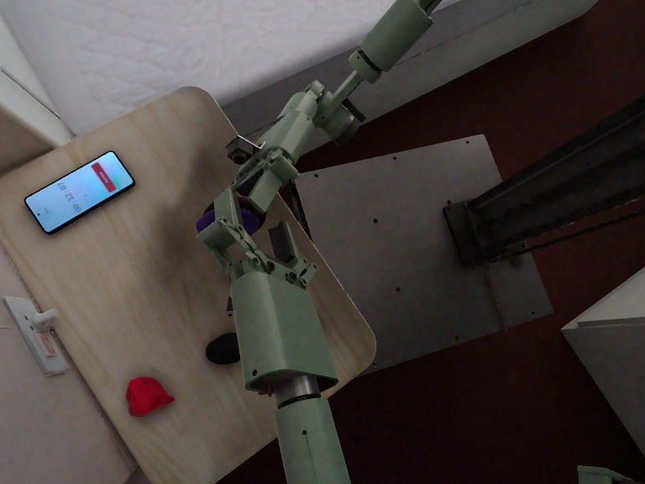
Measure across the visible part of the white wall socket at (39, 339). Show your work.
Actual size ≈ 12.2 cm
Endpoints: (15, 297), (58, 372)
Size in pixels = sqrt((58 - 15)^2 + (372 - 297)^2) = 86 px
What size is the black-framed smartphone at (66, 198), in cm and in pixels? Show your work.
Actual size ≈ 16.2 cm
Endpoints: (34, 218), (124, 165)
Size in pixels = sqrt((124 - 34)^2 + (218 - 165)^2) = 104 px
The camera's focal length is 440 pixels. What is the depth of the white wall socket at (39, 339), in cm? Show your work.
Distance = focal length * actual size / size in pixels = 440 * 12.2 / 86 = 62.4 cm
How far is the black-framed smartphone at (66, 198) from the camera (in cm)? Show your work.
Distance = focal length * actual size / size in pixels = 440 * 16.2 / 104 = 68.5 cm
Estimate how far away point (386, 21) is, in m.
0.64
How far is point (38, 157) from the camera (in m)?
0.74
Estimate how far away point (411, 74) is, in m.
1.42
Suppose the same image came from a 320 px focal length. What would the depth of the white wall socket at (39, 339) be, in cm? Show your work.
Distance = focal length * actual size / size in pixels = 320 * 12.2 / 86 = 45.4 cm
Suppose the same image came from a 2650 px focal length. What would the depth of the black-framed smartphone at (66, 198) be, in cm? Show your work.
Distance = focal length * actual size / size in pixels = 2650 * 16.2 / 104 = 412.8 cm
